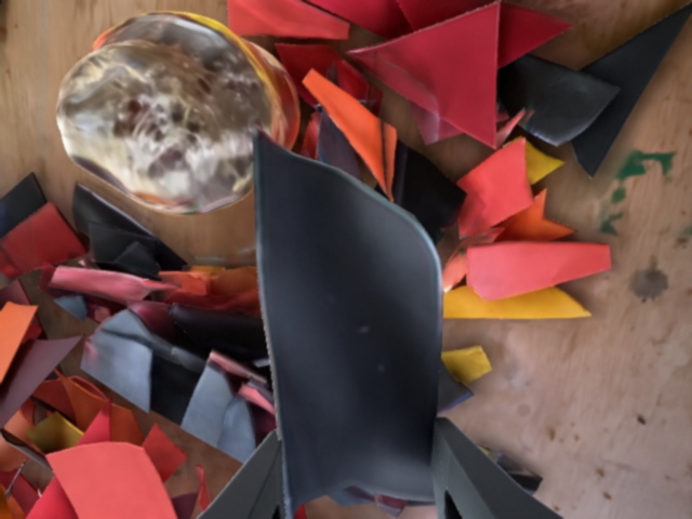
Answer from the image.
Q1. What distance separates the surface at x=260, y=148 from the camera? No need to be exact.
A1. 3 inches

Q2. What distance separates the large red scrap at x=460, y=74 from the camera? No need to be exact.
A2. 8 inches

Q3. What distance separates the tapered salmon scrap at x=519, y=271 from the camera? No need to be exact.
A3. 9 inches

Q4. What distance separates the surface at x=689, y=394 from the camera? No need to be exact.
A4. 10 inches

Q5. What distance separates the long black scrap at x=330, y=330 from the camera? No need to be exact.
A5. 4 inches

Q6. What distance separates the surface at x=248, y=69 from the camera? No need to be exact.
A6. 6 inches

